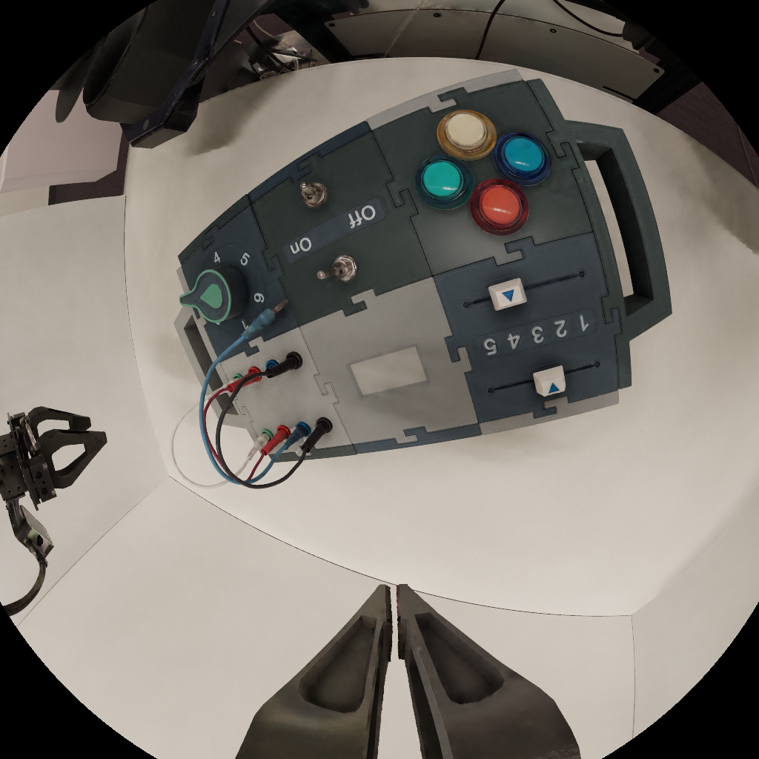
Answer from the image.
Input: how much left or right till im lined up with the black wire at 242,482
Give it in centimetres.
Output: left 8.8 cm
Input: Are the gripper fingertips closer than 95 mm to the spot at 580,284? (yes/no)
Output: no
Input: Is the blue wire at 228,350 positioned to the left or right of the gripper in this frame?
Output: left
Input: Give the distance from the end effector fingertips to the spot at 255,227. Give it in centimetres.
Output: 22.8 cm
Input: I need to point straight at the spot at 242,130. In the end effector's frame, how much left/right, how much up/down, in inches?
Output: left 6.2 in, then up 13.0 in
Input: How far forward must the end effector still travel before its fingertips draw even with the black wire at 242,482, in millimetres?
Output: 77 mm
